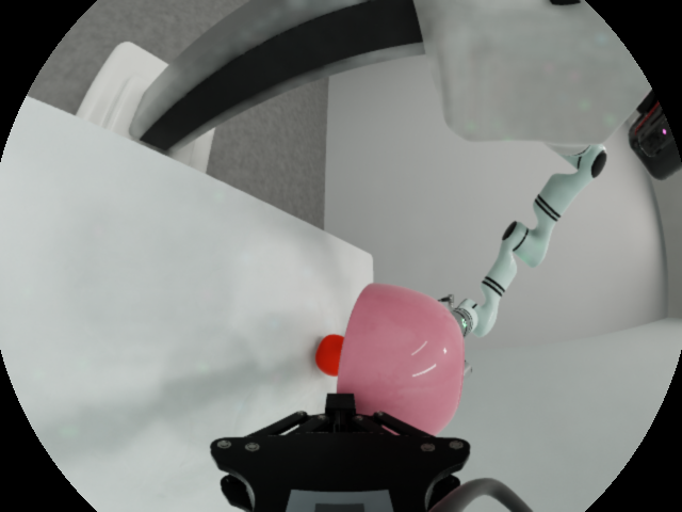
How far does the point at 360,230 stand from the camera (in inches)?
80.97

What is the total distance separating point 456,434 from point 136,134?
1.236m

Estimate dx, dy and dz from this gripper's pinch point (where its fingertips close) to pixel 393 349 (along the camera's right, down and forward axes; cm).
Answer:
(3.0, -3.4, 0.3)

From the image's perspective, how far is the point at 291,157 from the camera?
1.732 meters

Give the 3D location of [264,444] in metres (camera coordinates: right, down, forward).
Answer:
(-0.027, 0.066, 0.065)

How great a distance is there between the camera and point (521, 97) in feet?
0.493

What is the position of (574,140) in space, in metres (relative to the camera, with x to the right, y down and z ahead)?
(0.297, -0.147, 0.181)

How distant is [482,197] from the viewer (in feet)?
5.513

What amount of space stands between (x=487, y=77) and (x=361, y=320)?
8.63 inches

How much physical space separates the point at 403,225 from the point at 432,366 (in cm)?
187.6

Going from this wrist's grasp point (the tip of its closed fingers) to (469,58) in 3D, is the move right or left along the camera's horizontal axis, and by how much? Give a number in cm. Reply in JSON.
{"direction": "right", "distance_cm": 10.2}

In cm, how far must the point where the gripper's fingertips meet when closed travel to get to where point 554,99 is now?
31.6

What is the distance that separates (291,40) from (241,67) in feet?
0.331

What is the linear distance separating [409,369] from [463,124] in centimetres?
25.4

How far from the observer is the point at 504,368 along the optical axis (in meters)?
1.064

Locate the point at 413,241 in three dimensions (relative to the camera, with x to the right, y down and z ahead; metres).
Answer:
(0.577, -0.114, 1.867)

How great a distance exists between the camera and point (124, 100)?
13.76 inches

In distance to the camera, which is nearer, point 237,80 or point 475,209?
point 237,80

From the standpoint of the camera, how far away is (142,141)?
0.429 meters

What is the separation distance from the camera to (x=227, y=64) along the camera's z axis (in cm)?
28.0

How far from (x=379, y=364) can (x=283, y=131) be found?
1.865 metres

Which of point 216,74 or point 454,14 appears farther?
point 216,74

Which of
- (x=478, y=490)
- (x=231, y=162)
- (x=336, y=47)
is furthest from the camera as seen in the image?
(x=231, y=162)

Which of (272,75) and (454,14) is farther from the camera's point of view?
(272,75)

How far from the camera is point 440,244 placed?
70.06 inches

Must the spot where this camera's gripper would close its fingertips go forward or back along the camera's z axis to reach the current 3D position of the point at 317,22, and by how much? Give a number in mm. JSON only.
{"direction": "forward", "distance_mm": 98}

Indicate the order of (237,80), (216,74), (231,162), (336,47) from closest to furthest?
1. (336,47)
2. (216,74)
3. (237,80)
4. (231,162)
